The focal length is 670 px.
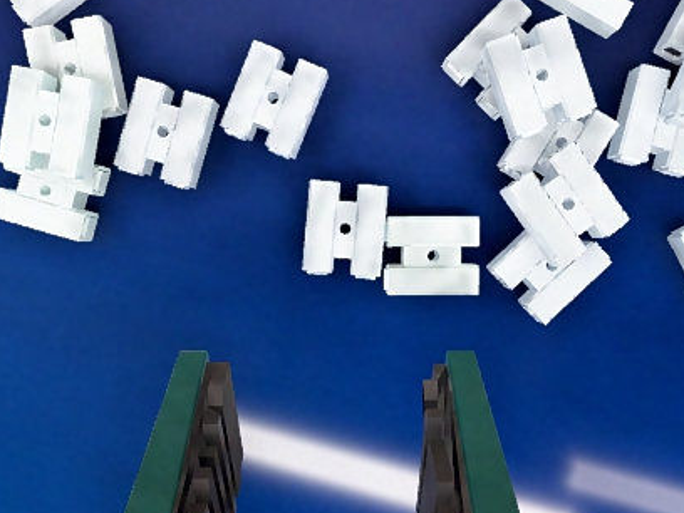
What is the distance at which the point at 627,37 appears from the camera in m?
0.154

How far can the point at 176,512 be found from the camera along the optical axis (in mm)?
78

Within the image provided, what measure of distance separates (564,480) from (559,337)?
3.4 centimetres

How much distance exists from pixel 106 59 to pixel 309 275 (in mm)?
65

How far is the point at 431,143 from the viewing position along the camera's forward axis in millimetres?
155

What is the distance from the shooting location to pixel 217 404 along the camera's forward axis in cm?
9.1

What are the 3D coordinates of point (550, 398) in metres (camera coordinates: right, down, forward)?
(0.049, 0.033, 0.156)

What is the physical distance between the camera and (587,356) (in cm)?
15.6

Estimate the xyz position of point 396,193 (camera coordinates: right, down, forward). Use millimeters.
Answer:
(13, -15, 155)

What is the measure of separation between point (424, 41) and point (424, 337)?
0.225ft

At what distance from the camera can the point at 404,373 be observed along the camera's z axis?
15.7cm

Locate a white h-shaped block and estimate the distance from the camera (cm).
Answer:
[398, 280], 14.8 cm

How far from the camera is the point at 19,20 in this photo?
15.5cm

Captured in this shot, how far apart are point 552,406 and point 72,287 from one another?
0.382 ft

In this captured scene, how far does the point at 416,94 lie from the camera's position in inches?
6.09
